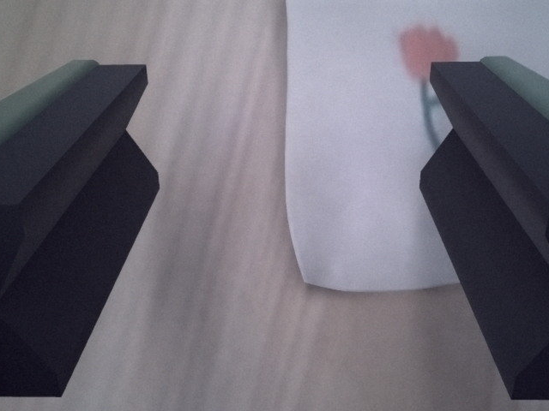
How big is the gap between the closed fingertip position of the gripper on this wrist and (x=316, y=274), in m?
0.040

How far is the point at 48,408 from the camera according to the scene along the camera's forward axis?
13.3 centimetres

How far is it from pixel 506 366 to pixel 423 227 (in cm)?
7.3

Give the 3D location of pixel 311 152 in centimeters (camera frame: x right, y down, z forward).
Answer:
(0.8, -1.2, 13.4)

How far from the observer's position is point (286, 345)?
0.133 metres

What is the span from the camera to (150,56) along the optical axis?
14.4 cm

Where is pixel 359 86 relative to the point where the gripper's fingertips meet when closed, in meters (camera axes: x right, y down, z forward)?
(0.017, -0.013, 0.034)

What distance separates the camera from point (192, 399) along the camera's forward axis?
0.132 metres

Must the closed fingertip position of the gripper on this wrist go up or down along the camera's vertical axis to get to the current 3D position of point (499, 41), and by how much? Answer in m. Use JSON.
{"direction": "up", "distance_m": 0.024}

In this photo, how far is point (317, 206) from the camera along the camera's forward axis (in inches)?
5.21

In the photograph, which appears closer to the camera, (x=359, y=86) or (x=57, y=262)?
(x=57, y=262)

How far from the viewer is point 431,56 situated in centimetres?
13.7

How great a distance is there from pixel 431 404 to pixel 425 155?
2.11 inches

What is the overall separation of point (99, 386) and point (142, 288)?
2.3cm

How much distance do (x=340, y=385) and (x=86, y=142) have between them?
3.39 inches

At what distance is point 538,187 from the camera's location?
5.2 centimetres

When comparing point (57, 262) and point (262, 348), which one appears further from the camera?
point (262, 348)

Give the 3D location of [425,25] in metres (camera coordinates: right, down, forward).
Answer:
(0.034, -0.041, 0.139)

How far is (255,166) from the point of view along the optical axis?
139 millimetres

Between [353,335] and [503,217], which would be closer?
[503,217]

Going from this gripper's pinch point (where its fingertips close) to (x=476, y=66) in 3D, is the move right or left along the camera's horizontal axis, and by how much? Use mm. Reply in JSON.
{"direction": "right", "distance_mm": 28}

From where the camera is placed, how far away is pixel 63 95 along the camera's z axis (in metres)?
0.081

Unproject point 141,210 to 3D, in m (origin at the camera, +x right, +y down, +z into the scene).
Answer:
(-0.020, 0.001, 0.093)

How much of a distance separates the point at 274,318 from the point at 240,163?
1.40 inches

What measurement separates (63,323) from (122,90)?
33 millimetres
